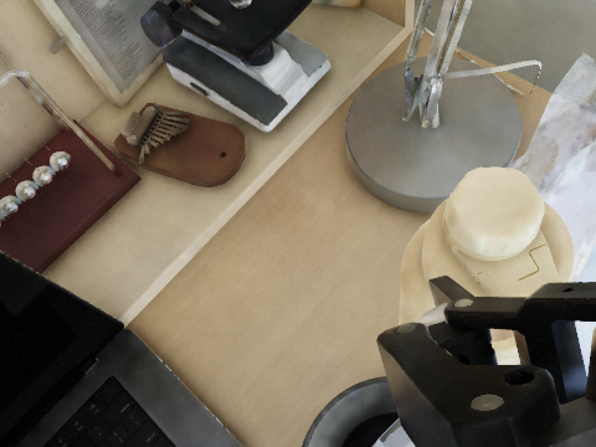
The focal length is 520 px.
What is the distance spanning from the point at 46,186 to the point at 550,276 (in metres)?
0.494

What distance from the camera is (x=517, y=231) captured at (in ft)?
0.737

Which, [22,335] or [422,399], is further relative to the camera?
[22,335]

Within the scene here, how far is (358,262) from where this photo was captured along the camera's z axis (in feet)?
1.667

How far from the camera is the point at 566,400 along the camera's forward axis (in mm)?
125

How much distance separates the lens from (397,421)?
328 millimetres

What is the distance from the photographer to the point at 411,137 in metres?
0.519

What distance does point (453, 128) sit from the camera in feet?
1.690

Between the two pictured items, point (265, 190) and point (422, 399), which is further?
point (265, 190)

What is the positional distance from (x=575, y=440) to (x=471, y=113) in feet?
1.537

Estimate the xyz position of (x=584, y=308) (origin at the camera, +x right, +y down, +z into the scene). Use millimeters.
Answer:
(64, 19, 116)

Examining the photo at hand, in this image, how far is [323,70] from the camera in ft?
1.894

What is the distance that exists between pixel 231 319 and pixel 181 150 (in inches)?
7.44

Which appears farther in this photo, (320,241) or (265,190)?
(265,190)

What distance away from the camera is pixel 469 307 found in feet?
0.470

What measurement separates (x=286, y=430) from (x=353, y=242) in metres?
0.184

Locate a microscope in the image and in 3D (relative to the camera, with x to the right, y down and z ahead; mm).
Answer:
(230, 60), at (-72, -174, 561)

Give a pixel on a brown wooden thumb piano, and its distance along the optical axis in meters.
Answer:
(167, 152), 0.564 meters

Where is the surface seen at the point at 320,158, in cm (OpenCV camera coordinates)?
(2.5, -7.1, 56.7)
